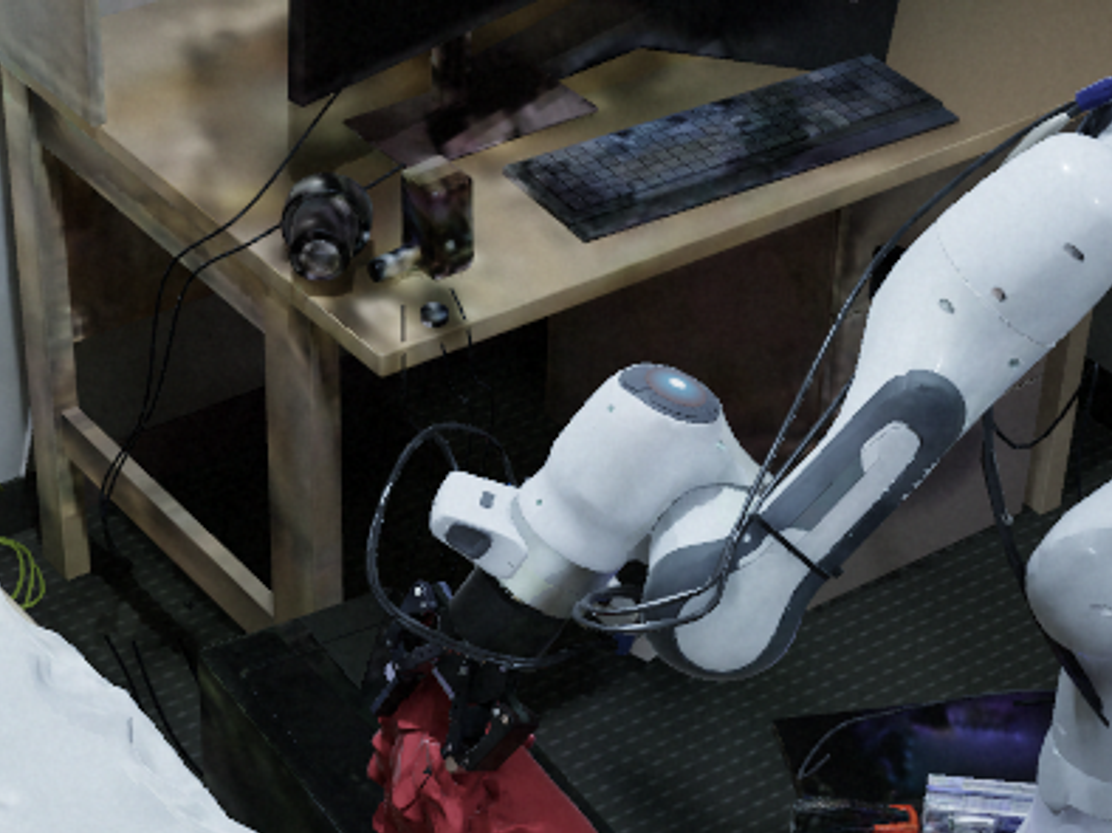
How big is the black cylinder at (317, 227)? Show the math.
Actual size ≈ 9.5 cm
Endpoints: (280, 227), (371, 227)
Size in pixels = 371 − 280 = 91 px
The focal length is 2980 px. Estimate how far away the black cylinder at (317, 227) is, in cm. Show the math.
Distance from the camera = focal length × actual size / size in pixels = 2980 × 9.5 / 91 = 311.1 cm
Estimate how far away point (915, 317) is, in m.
1.878
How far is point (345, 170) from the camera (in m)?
3.285
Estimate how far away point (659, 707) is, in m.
3.755
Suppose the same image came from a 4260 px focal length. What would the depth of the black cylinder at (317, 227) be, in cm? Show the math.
Distance from the camera = focal length × actual size / size in pixels = 4260 × 9.5 / 91 = 444.7 cm
